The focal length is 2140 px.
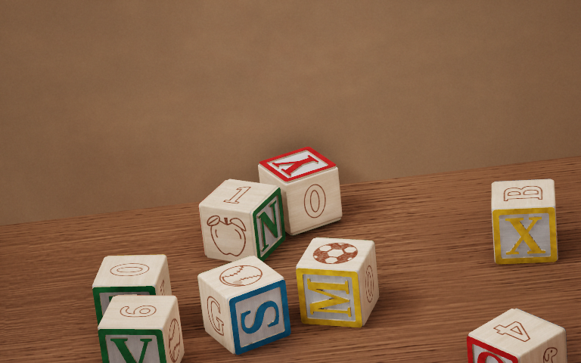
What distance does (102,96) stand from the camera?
1.065m

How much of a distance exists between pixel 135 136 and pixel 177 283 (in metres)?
0.095

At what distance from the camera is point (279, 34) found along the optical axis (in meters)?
1.058

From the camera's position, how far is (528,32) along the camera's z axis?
1.068 meters

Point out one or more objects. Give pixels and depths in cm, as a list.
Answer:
- white cube [255,215]: 101.4 cm

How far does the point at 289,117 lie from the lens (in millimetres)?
1078

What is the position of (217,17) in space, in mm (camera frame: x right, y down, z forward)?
(-36, -80, 1051)

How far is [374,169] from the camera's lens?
1.094 meters

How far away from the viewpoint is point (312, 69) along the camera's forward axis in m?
1.067

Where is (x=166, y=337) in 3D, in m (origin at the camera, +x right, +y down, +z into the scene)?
(-0.054, 0.067, 0.925)

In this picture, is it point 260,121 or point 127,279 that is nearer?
point 127,279

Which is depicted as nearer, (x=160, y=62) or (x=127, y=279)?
(x=127, y=279)

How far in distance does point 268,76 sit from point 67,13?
0.344ft

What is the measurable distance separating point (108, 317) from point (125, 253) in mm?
120

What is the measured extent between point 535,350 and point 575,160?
236mm

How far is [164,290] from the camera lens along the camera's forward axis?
38.31 inches

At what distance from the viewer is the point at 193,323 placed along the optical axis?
0.981 metres

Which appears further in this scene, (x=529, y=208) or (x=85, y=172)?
(x=85, y=172)
